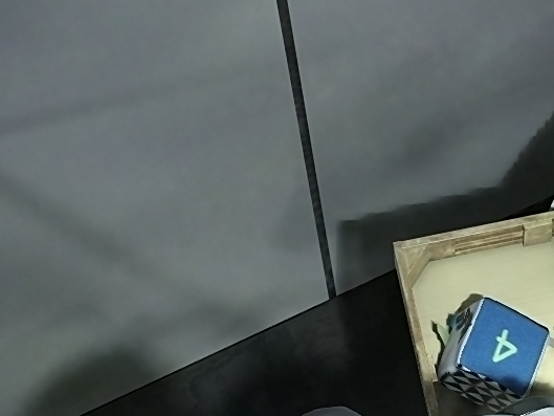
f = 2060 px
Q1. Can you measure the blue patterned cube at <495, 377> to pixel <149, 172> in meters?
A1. Approx. 0.55 metres

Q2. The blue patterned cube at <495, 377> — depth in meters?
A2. Approx. 2.03 metres

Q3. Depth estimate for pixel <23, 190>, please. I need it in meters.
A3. Approx. 2.30 metres

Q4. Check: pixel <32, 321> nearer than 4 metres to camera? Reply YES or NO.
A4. YES

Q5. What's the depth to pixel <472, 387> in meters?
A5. Approx. 2.07 metres

